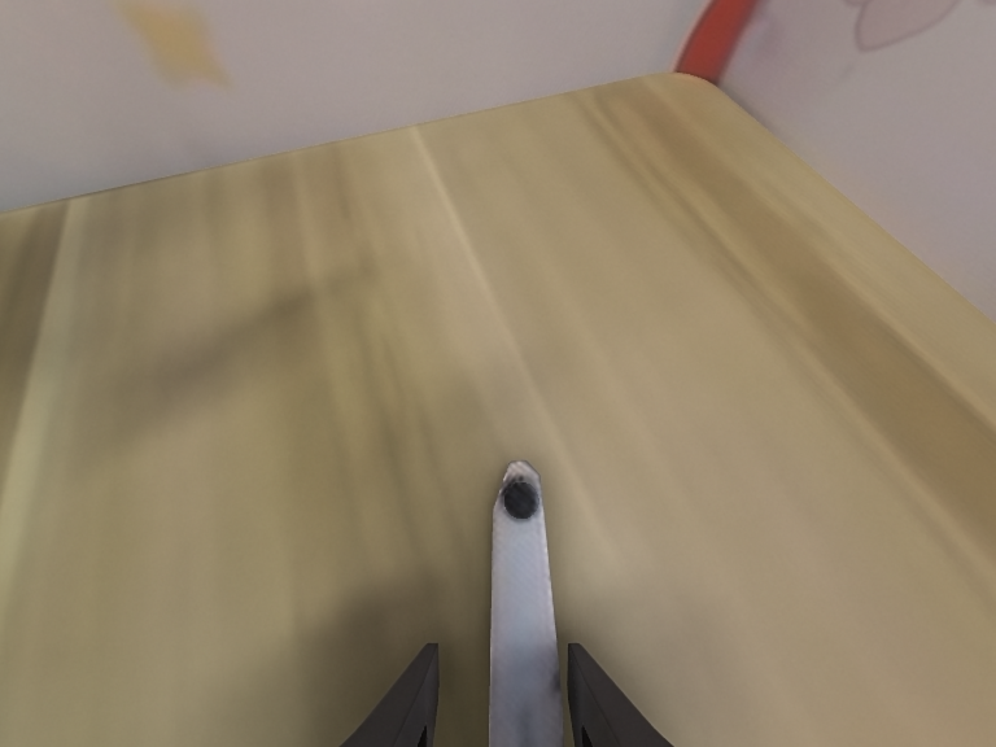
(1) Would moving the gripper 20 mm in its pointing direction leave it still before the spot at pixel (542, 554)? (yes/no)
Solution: no
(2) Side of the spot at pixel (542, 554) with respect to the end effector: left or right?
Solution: right
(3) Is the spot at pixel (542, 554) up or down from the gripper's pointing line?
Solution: up
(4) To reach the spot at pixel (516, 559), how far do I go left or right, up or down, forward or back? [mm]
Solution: right 4 mm, then up 24 mm, then forward 7 mm
